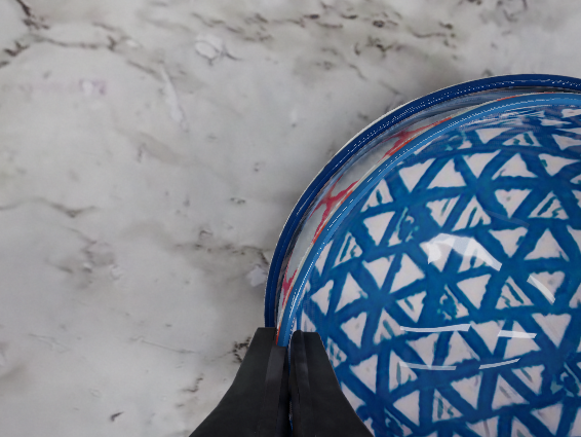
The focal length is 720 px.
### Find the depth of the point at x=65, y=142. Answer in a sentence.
Relative to the camera, the point at x=65, y=142 sits at a depth of 20.2 centimetres.

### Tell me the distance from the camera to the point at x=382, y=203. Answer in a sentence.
From the lens, the point at x=382, y=203 is about 19.5 centimetres away.

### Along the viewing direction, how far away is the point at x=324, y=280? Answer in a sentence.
The depth at the point at x=324, y=280 is 19.4 centimetres.

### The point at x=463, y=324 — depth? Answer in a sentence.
From the viewpoint of this photo, the point at x=463, y=324 is 21.8 centimetres away.

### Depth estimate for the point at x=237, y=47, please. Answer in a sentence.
Relative to the camera, the point at x=237, y=47 sits at a depth of 20.3 centimetres.

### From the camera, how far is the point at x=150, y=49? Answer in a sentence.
The distance from the camera to the point at x=150, y=49 is 19.8 centimetres.

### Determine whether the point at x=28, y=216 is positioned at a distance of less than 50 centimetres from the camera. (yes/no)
yes

